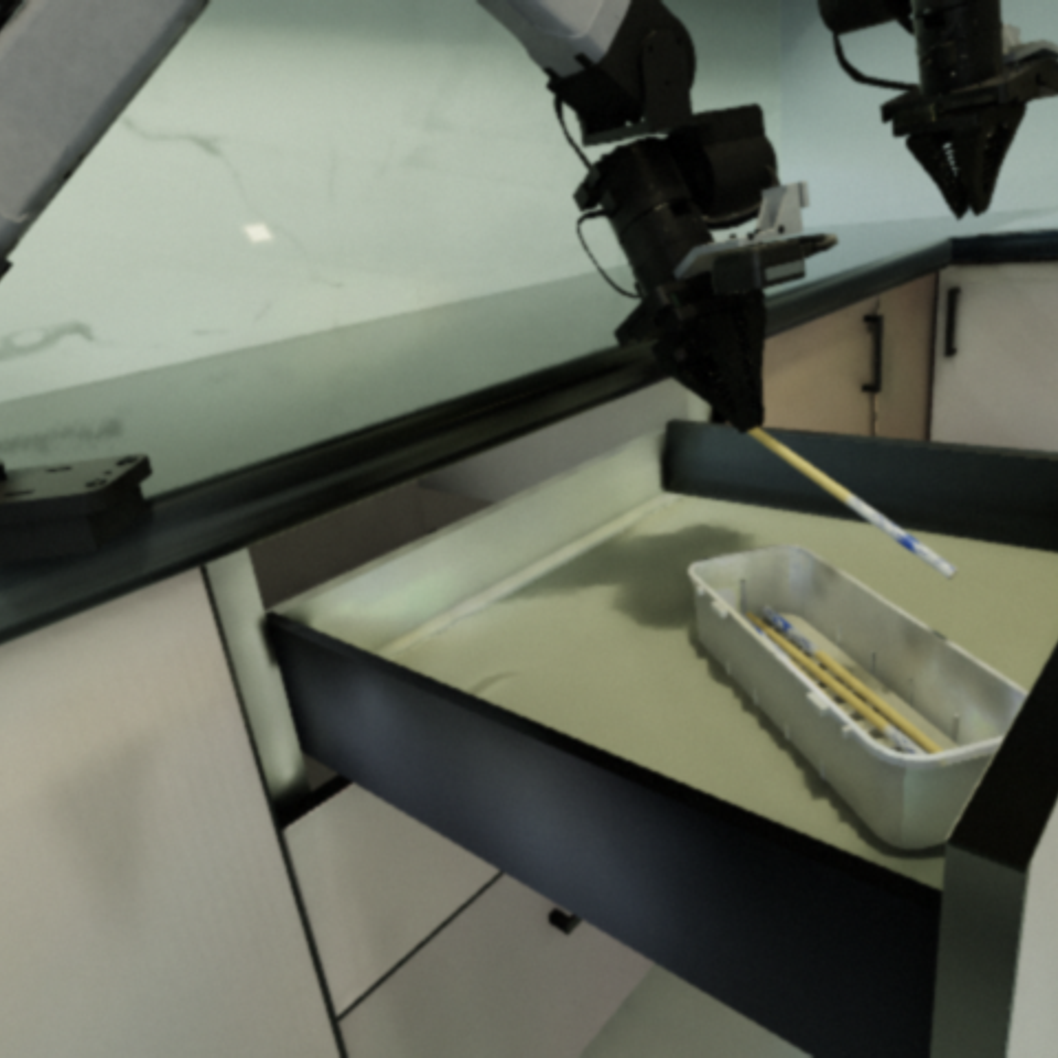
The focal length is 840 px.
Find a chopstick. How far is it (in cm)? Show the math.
Location: (876, 519)
Edge pixels: (751, 430), (954, 575)
Apparent size = √((954 − 751)² + (575 − 430)²) = 249 px
True size ≈ 15.8 cm
Distance from the camera = focal length × true size ÷ apparent size = 840 × 15.8 ÷ 249 = 53.3 cm
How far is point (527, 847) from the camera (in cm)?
46.2
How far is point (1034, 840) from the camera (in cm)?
22.6
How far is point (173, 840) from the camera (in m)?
0.53
